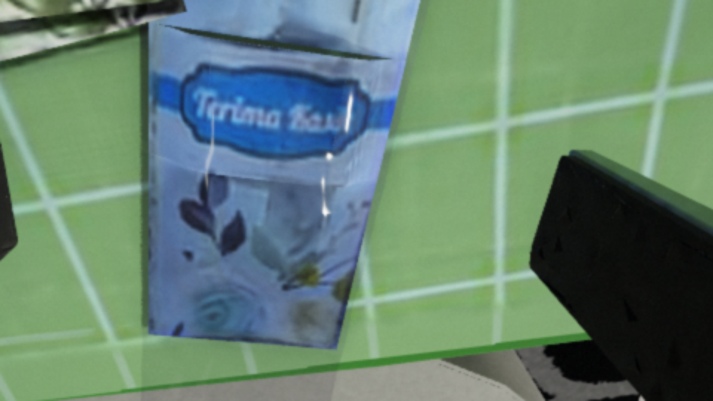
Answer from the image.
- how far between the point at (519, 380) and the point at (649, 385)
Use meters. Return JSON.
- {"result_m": 0.304}
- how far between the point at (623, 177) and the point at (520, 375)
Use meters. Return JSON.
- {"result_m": 0.316}
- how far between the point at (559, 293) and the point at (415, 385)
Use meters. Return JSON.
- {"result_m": 0.233}
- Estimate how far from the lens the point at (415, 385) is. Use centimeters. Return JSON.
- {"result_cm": 30.2}
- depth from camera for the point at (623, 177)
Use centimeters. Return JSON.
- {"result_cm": 8.1}
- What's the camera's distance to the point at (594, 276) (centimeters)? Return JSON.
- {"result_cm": 8.0}
